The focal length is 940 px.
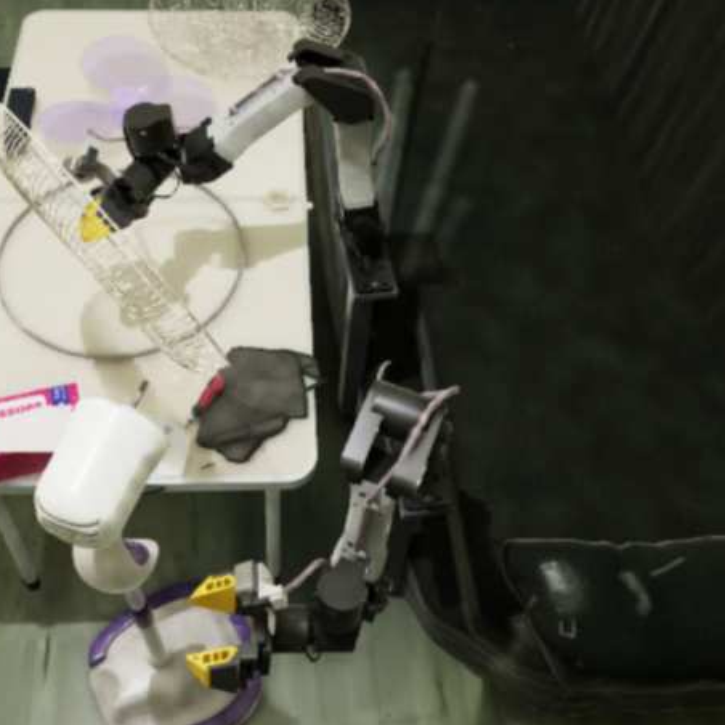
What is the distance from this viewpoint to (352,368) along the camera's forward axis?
6.511 feet

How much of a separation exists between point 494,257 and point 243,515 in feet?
2.485

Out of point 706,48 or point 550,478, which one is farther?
point 706,48

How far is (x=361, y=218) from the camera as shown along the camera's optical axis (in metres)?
1.575

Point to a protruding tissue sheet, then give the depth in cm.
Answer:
(53,425), 135.5 cm

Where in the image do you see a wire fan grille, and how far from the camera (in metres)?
(257, 32), 2.048 metres

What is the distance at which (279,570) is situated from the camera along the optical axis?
1.904 m

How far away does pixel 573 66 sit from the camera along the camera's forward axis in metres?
2.319

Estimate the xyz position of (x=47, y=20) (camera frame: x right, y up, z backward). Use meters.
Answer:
(-0.712, 0.774, -2.054)

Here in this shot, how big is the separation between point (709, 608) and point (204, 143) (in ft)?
3.229

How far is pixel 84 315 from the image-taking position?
5.244 ft

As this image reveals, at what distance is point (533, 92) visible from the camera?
2.246 metres

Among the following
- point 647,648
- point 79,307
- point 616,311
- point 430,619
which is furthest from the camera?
point 616,311

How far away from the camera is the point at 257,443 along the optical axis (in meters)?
1.468

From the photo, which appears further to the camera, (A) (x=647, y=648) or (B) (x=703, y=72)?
(B) (x=703, y=72)

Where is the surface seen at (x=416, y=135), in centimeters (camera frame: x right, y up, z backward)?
(12.3, 52.1, -214.1)

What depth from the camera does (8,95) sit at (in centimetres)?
186.2

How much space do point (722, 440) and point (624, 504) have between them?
0.241 meters

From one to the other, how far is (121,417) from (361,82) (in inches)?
24.74
